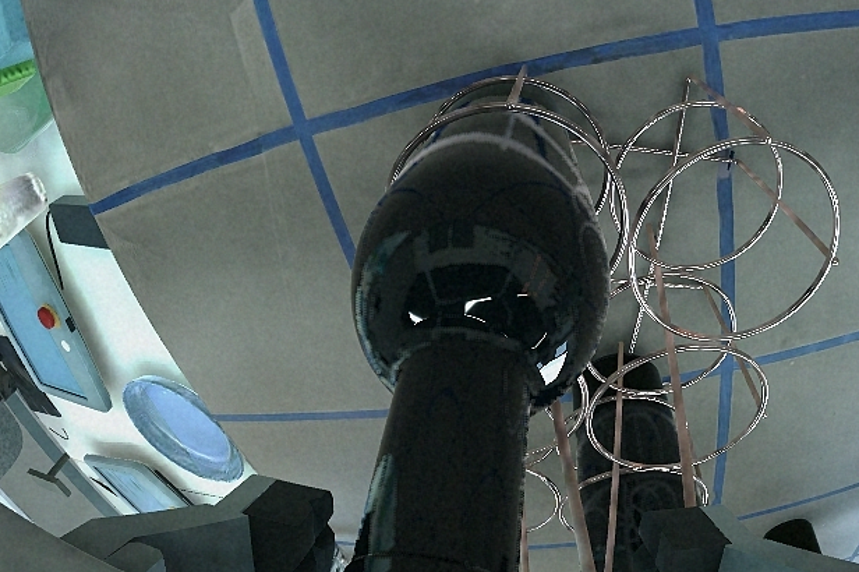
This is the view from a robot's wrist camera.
pixel <636, 221> left-right offset from the jaws (cm; count right as positive) = 5.1
lateral gap from the gripper to pixel <593, 569> (cm; use signs: + is right) = 2.5
remaining stroke from the fingertips to pixel <593, 569> (cm) = 2.4
remaining stroke from the fingertips to pixel <636, 221> (cm) = 8.6
